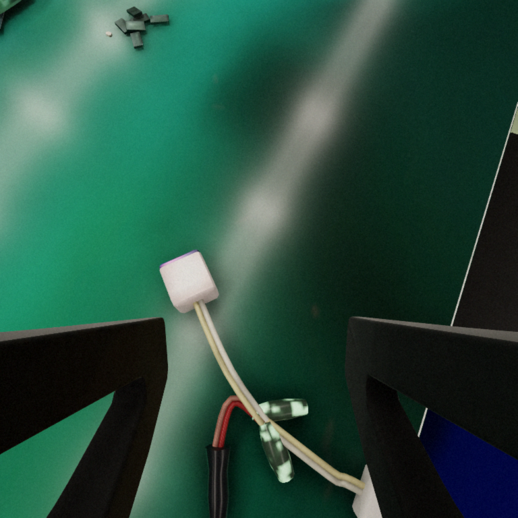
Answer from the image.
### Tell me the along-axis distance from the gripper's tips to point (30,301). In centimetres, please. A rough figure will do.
About 8 cm along the axis.

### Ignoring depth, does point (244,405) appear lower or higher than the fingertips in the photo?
Point (244,405) is lower in the photo.

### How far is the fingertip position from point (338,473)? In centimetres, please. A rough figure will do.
That's about 8 cm.

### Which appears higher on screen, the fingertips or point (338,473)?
The fingertips are higher in the picture.

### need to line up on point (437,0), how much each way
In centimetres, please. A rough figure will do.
Adjust 11 cm to the right and 14 cm up.

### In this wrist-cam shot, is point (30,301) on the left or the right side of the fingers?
Easy: left.

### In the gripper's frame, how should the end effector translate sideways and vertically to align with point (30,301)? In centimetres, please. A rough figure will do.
To center point (30,301) on the tool axis, the gripper moves 10 cm to the left and 2 cm down.

